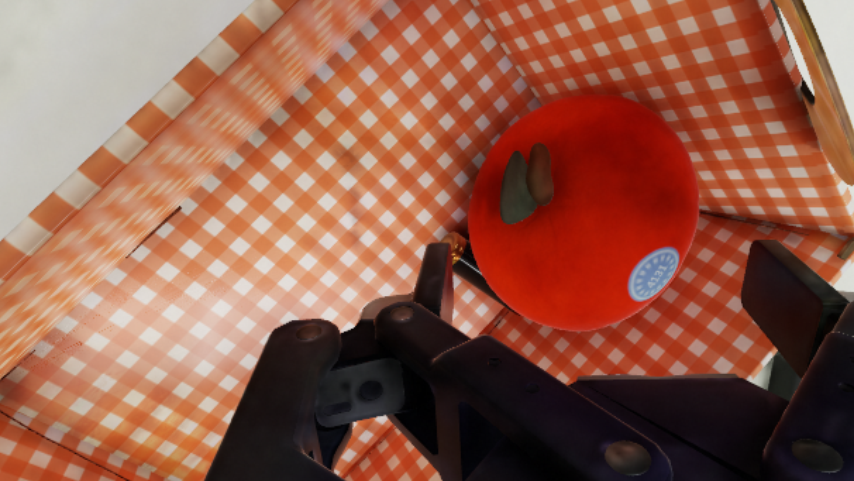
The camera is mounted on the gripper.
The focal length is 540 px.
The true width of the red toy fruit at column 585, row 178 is 8.0 centimeters.
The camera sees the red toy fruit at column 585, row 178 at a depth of 17.0 centimeters.
